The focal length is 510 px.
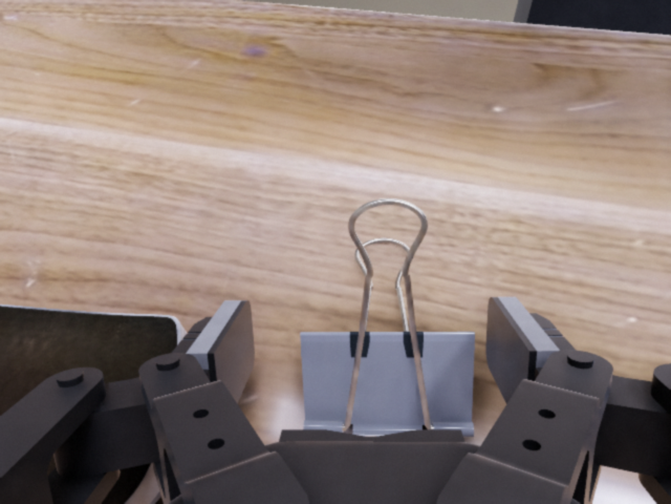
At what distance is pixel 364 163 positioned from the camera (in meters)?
0.217

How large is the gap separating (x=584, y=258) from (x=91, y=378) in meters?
0.164

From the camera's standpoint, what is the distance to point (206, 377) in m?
0.104

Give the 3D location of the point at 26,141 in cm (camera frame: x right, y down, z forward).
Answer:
(-14.5, -5.2, 24.0)

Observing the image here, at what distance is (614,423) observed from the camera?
0.099 meters

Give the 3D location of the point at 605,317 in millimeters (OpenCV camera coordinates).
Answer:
(92, 22, 174)

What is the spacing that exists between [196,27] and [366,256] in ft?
0.657

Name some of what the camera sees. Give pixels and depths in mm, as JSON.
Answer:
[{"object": "grey paper clamp", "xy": [408, 377], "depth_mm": 151}]

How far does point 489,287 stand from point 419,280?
24 mm

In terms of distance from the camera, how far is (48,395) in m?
0.100

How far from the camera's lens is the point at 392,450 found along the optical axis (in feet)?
0.267

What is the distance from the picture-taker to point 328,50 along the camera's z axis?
0.257 m

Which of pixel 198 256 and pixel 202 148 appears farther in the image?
pixel 202 148

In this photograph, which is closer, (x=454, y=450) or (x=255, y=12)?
(x=454, y=450)

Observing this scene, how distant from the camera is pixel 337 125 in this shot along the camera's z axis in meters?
0.230

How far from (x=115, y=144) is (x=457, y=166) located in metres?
0.153

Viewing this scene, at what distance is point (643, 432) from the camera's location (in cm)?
9.8

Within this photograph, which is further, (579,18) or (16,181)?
(579,18)
